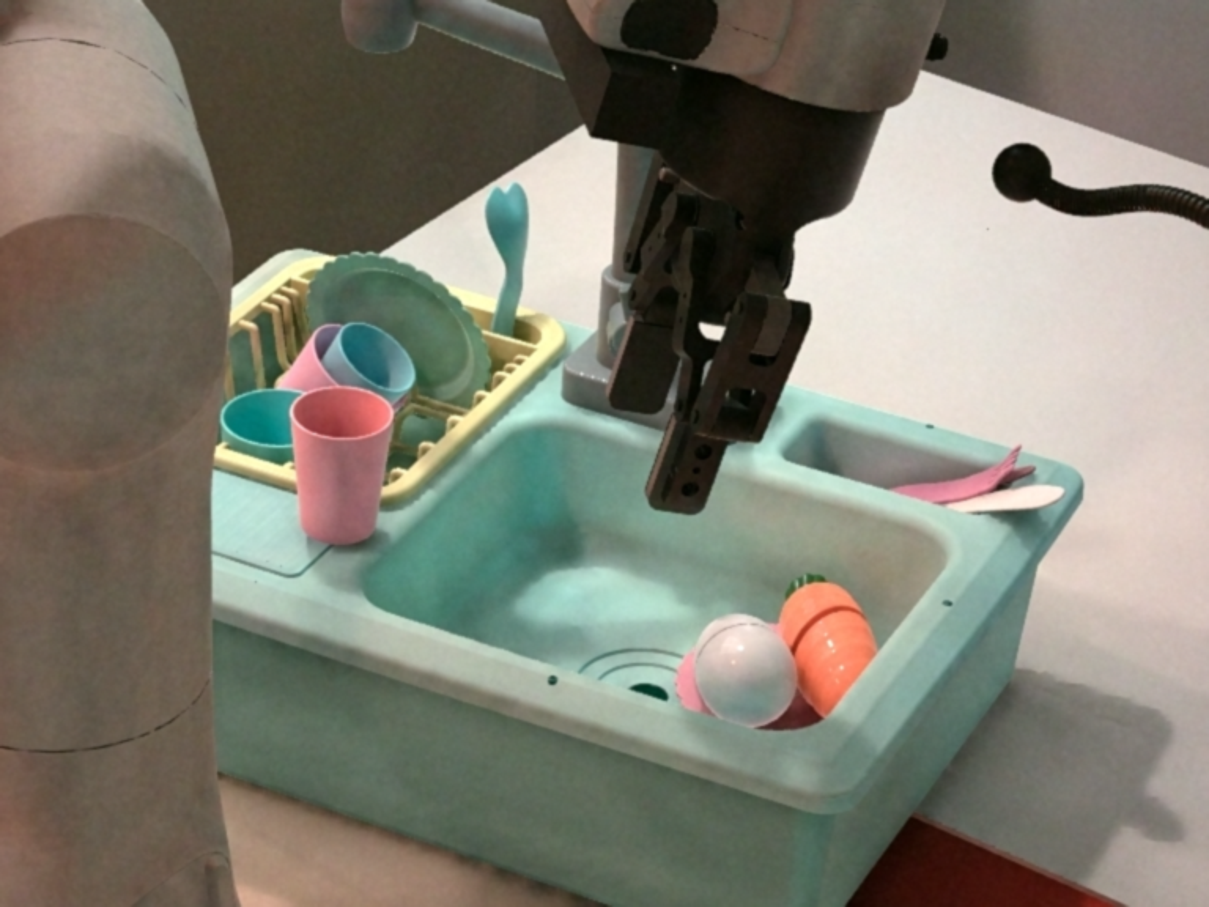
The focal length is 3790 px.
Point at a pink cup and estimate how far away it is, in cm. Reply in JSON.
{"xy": [347, 501], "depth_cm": 151.1}
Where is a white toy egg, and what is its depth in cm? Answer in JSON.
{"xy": [748, 676], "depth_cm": 151.0}
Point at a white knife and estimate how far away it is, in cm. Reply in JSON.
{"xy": [975, 506], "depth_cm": 158.1}
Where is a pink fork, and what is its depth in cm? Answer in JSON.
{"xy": [990, 481], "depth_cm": 159.2}
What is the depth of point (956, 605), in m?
1.513
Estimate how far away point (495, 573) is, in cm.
162.3
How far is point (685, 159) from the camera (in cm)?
131.9
